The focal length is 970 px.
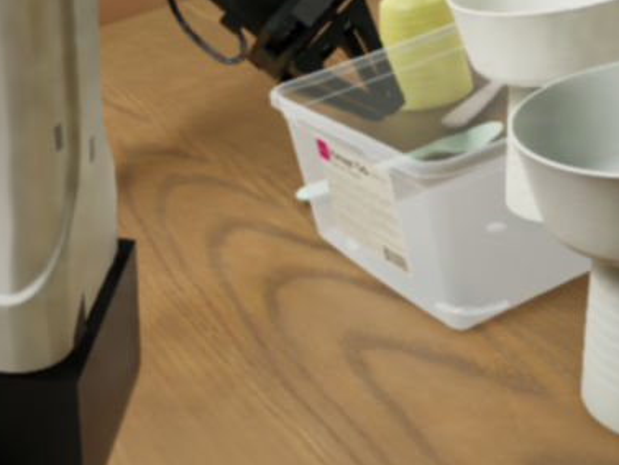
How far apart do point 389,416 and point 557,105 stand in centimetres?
15.9

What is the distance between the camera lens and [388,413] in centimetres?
45.2

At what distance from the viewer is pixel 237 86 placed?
0.950 m

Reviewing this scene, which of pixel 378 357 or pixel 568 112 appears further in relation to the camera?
pixel 378 357

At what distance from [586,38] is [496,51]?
4.8cm

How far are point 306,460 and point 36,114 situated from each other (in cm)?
28.5

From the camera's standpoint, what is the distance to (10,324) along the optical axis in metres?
0.191

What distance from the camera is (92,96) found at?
8.02 inches

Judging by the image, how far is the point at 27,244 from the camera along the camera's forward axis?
0.188 metres

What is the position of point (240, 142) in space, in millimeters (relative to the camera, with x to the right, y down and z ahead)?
(-57, -75, 812)

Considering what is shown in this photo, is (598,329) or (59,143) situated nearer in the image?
(59,143)

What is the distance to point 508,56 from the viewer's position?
523 mm

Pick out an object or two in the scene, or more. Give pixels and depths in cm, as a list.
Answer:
- white bowl (565, 0): 59.9 cm

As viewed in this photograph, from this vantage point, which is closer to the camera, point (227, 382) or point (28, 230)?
point (28, 230)

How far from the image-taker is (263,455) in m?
0.443

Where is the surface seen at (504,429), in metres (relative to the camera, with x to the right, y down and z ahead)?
(0.087, 0.087, 0.425)

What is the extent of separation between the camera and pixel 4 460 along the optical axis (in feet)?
0.681

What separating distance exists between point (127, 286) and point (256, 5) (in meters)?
0.428
